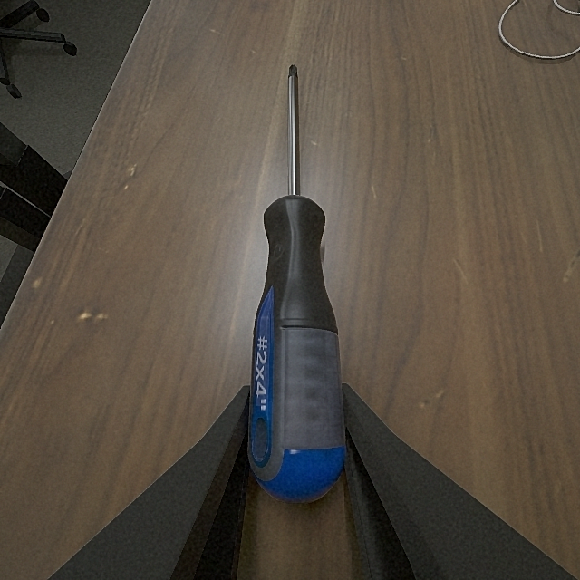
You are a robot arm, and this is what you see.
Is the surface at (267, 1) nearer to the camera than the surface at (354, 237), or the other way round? the surface at (354, 237)
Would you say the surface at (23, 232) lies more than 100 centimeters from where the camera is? no
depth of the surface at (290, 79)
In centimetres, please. approx. 16.2 centimeters
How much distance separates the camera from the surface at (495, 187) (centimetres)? approx. 15.4 centimeters
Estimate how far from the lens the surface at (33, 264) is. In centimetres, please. approx. 14.4 centimeters
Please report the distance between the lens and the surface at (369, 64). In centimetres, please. approx. 18.6 centimeters
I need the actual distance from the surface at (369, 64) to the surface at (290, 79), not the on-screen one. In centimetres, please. approx. 6.4 centimeters
